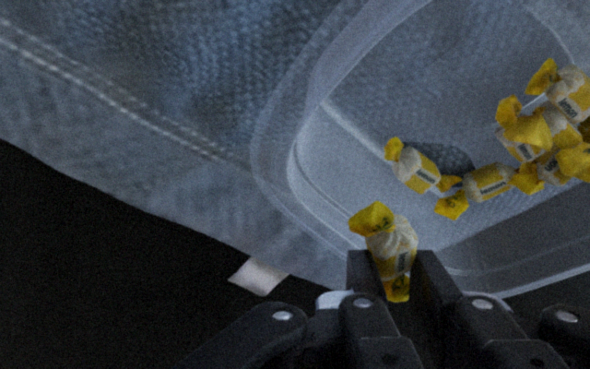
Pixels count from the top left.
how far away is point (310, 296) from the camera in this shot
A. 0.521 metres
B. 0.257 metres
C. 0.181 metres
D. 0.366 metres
D. 0.366 metres
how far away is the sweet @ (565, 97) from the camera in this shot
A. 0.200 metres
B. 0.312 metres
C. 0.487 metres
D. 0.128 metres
A. 0.200 metres
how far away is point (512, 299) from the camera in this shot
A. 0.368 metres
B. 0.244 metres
A. 0.368 metres
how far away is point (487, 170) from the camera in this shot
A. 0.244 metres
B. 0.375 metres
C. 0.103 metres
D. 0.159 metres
A. 0.244 metres
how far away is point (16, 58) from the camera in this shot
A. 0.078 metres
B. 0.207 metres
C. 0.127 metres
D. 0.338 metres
B. 0.207 metres
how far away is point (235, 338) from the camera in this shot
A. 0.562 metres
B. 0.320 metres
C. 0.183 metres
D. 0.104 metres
D. 0.104 metres
